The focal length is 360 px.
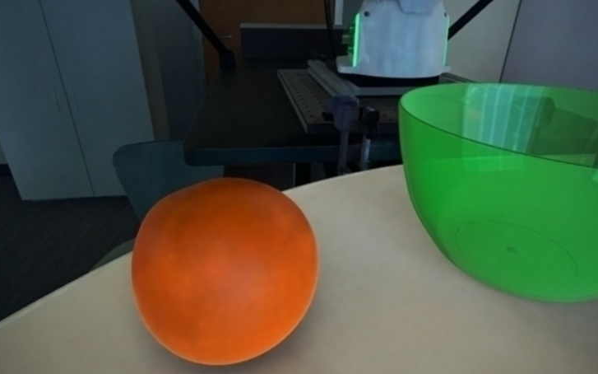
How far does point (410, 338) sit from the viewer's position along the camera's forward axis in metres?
0.157

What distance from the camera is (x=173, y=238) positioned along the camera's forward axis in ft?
0.376

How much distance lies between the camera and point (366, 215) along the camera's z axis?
9.86 inches

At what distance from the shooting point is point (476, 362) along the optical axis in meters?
0.147

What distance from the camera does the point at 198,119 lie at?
502mm

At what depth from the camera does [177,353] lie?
0.123m

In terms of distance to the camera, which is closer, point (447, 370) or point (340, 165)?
point (447, 370)

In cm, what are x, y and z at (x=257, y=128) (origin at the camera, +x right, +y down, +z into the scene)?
(-5.5, -7.8, 47.3)

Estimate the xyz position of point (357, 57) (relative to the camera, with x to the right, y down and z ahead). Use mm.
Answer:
(90, -199, 552)

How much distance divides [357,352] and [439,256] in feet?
0.290

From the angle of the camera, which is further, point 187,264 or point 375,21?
point 375,21

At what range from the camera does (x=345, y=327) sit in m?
0.162

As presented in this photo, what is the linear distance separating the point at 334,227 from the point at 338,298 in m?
0.065

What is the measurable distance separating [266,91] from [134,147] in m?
0.706

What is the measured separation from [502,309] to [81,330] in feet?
0.644

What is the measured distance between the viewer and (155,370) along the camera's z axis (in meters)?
0.141

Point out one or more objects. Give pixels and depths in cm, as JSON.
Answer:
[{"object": "round fruit", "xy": [226, 266], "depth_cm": 11.0}]

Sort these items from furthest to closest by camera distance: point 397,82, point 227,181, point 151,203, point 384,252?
point 151,203 → point 397,82 → point 384,252 → point 227,181
